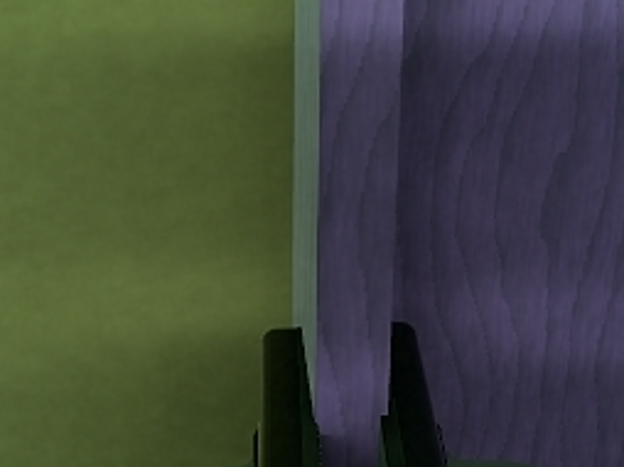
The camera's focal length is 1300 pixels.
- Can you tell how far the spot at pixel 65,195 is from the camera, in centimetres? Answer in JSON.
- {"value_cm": 20.0}
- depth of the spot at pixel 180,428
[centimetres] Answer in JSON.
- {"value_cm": 21.9}
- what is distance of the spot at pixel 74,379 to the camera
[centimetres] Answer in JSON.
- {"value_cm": 21.4}
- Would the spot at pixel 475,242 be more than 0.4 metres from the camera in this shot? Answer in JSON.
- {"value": false}
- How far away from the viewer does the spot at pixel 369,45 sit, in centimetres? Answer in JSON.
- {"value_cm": 12.5}
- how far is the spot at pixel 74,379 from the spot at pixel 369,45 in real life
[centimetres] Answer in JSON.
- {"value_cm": 10.8}
